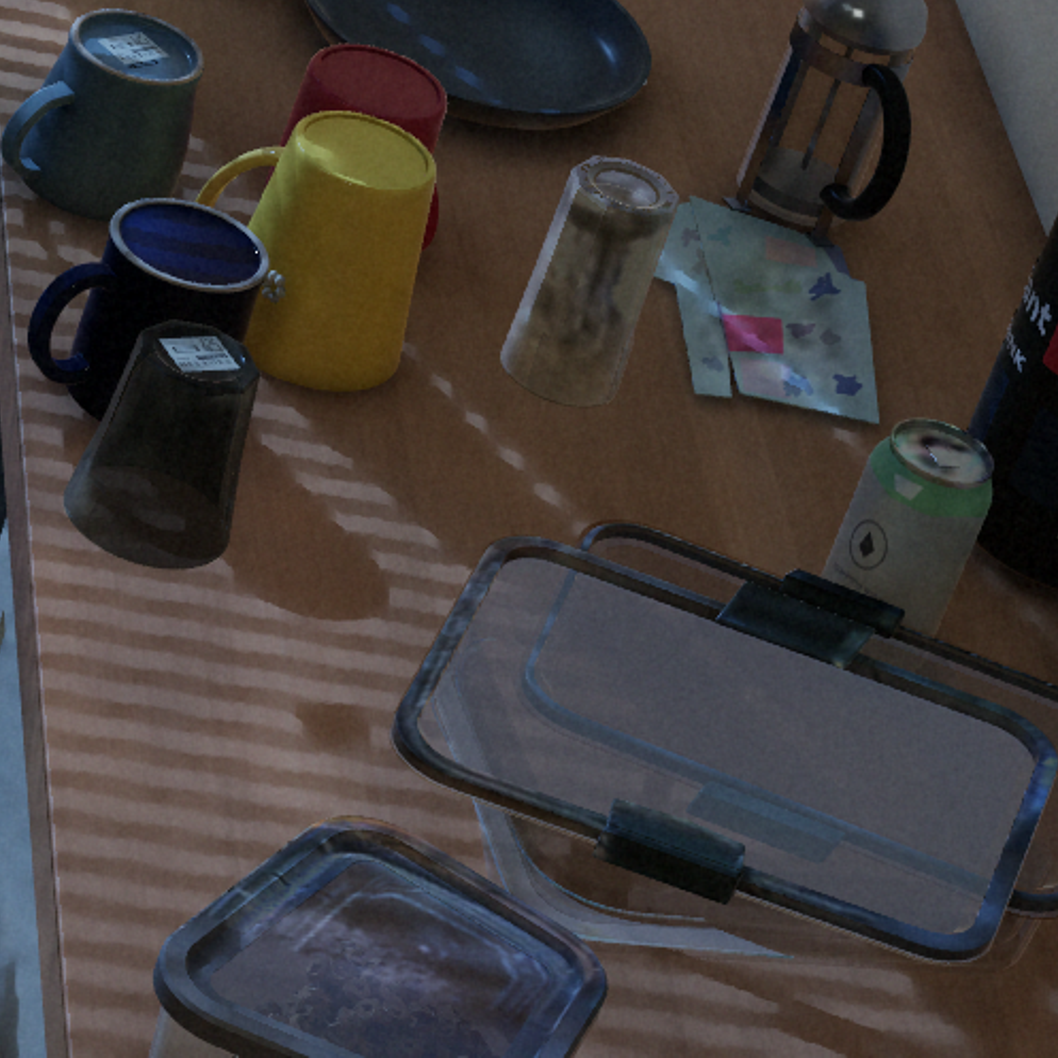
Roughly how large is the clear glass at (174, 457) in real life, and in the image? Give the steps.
Real size ≈ 12.1 cm
Edges: (125, 561), (231, 338)
Size in pixels = √((231 − 125)² + (561 − 338)²) = 247 px
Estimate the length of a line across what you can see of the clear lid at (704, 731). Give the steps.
Real size ≈ 29.1 cm
Edges: (436, 633), (1028, 851)
Size in pixels = √((1028 − 436)² + (851 − 633)²) = 631 px
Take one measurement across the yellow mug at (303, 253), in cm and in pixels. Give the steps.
Real size ≈ 14.4 cm
Edges: (278, 378), (332, 110)
Size in pixels = √((332 − 278)² + (378 − 110)²) = 273 px
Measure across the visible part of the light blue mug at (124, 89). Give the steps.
Real size ≈ 11.9 cm
Edges: (64, 210), (160, 19)
Size in pixels = √((160 − 64)² + (210 − 19)²) = 214 px
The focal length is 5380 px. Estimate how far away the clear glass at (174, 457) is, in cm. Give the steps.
Distance = focal length × real size ÷ size in pixels = 5380 × 12.1 ÷ 247 = 263.6 cm
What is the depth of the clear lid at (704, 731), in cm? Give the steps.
Distance = focal length × real size ÷ size in pixels = 5380 × 29.1 ÷ 631 = 248.1 cm
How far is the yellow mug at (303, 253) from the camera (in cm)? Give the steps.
Distance = focal length × real size ÷ size in pixels = 5380 × 14.4 ÷ 273 = 283.8 cm
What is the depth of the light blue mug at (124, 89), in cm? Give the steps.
Distance = focal length × real size ÷ size in pixels = 5380 × 11.9 ÷ 214 = 299.2 cm
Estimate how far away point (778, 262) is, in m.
3.06
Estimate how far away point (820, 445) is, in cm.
290.9
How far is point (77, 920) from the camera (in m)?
2.40
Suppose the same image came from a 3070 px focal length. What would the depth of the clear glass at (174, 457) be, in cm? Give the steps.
Distance = focal length × real size ÷ size in pixels = 3070 × 12.1 ÷ 247 = 150.4 cm
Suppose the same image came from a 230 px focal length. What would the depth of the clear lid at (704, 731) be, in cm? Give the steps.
Distance = focal length × real size ÷ size in pixels = 230 × 29.1 ÷ 631 = 10.6 cm
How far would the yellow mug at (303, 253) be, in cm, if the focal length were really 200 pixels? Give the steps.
Distance = focal length × real size ÷ size in pixels = 200 × 14.4 ÷ 273 = 10.5 cm
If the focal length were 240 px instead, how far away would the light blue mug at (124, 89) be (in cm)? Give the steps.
Distance = focal length × real size ÷ size in pixels = 240 × 11.9 ÷ 214 = 13.3 cm
